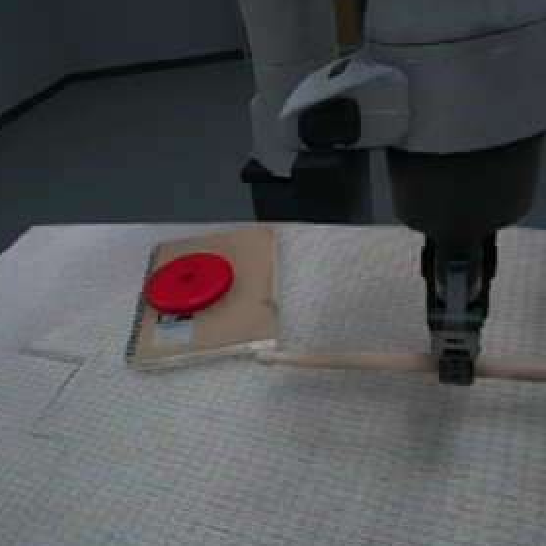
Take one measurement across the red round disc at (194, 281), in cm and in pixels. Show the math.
Physical size: about 9.3 cm
Edges: (146, 298), (231, 270)
Apparent size = sqrt((231 - 146)^2 + (298 - 270)^2) = 89 px
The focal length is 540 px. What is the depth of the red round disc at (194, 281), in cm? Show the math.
Depth = focal length * physical size / apparent size = 540 * 9.3 / 89 = 56.4 cm
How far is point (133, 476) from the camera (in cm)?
42.3
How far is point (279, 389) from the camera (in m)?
0.460
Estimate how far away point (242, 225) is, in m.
0.684
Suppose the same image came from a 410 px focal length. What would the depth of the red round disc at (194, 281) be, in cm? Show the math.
Depth = focal length * physical size / apparent size = 410 * 9.3 / 89 = 42.8 cm
